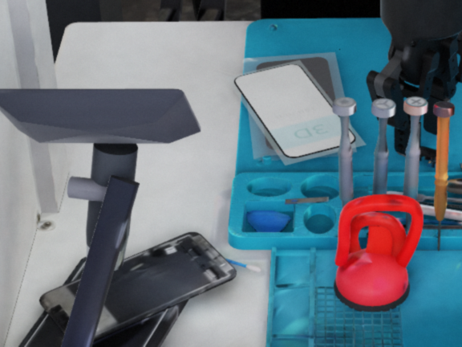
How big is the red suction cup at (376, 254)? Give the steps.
Actual size ≈ 9.1 cm
Edges: (371, 311), (383, 194)
Size in the image = √((383 - 371)² + (311 - 194)²) = 118 px
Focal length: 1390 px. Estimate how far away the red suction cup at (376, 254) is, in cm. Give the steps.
Distance from the camera = focal length · actual size / size in the image = 1390 · 9.1 / 118 = 107.2 cm
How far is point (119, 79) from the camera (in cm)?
134.3
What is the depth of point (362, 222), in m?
1.06
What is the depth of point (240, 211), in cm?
114.8
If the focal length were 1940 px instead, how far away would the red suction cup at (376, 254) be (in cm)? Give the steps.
Distance from the camera = focal length · actual size / size in the image = 1940 · 9.1 / 118 = 149.6 cm
